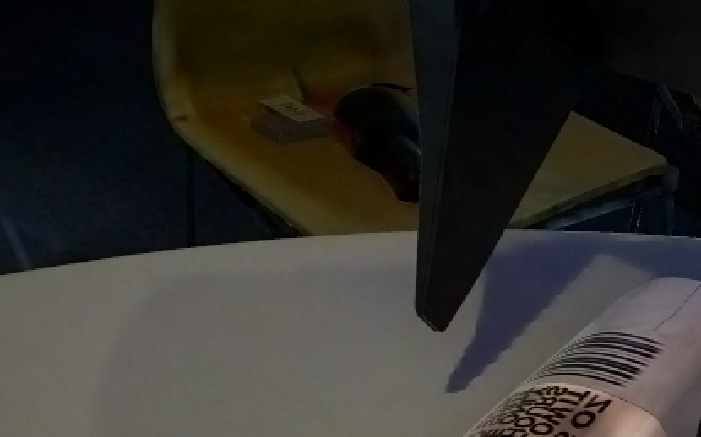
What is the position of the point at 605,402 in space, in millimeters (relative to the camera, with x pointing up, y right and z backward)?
(-36, 50, -196)

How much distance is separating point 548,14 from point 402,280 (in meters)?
0.10

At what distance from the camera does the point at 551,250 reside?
301 mm

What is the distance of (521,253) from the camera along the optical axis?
0.30 m

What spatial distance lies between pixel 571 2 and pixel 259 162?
0.84m

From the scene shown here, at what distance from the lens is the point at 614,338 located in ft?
0.71

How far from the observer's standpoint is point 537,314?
0.906ft

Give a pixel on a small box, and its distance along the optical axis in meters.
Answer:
(284, 125), 1.121 meters

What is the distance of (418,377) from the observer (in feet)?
0.85

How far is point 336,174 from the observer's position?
1.06 metres

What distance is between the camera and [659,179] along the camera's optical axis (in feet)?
3.56

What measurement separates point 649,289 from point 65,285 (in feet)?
0.55

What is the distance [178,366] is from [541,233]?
0.11m

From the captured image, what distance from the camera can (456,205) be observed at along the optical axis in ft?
0.72

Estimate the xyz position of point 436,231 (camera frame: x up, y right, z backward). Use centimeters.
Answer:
(-0.3, 1.9, -21.8)
